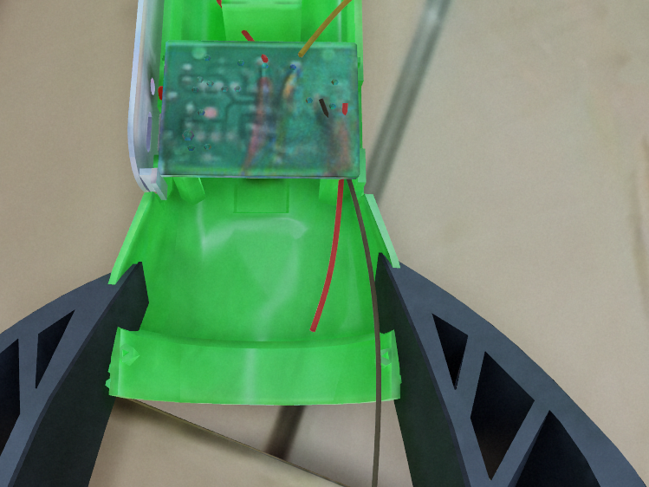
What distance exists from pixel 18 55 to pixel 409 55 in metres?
0.10

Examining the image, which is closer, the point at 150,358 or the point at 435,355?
the point at 435,355

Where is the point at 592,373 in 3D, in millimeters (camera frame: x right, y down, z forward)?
(61, 30, 159)

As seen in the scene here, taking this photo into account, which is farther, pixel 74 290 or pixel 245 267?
pixel 245 267

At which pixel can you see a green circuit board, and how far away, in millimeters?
[211, 123], 121 millimeters

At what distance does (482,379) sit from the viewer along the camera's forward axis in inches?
4.12

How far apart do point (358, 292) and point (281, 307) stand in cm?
1.7

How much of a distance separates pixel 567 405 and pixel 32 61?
13.9cm

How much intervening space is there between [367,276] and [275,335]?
2.4cm

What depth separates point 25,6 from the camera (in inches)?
6.32

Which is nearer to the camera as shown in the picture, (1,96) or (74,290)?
(74,290)

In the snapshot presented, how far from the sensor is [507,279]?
0.16 metres

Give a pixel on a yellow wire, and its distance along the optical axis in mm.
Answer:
(315, 33), 127 mm

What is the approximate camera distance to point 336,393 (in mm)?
129

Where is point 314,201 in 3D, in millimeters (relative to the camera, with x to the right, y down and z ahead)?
(-2, -8, 137)

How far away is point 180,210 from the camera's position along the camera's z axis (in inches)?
5.25

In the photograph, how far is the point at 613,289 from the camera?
0.16 meters

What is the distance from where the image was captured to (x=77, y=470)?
101 millimetres

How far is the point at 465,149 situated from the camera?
165mm
